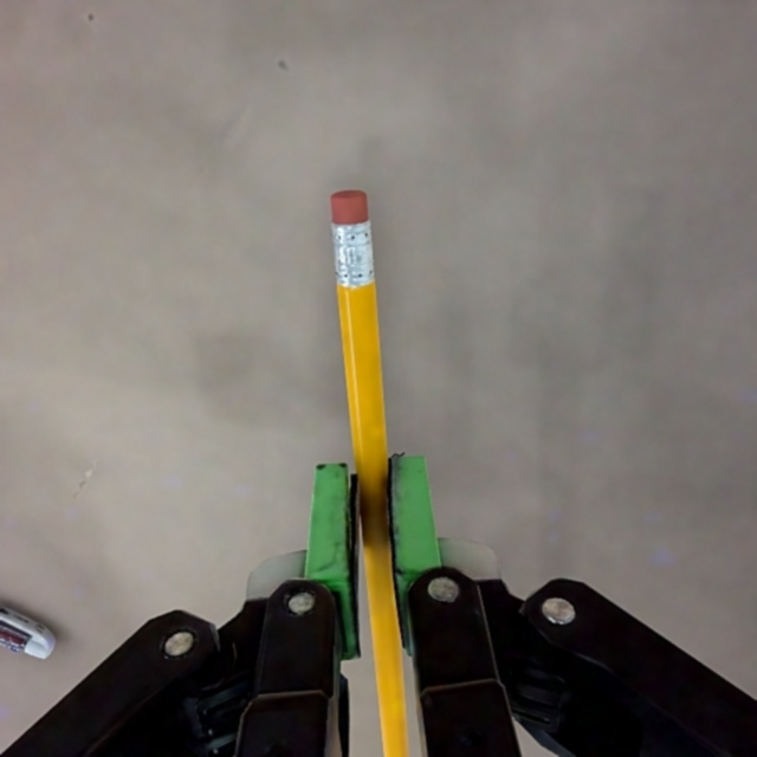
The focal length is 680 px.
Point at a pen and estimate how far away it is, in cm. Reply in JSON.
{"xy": [26, 628], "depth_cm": 26.3}
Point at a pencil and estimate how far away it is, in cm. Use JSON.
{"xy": [386, 648], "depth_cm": 17.3}
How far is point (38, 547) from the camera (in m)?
0.246
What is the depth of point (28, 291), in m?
0.190
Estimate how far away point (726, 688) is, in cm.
9.4
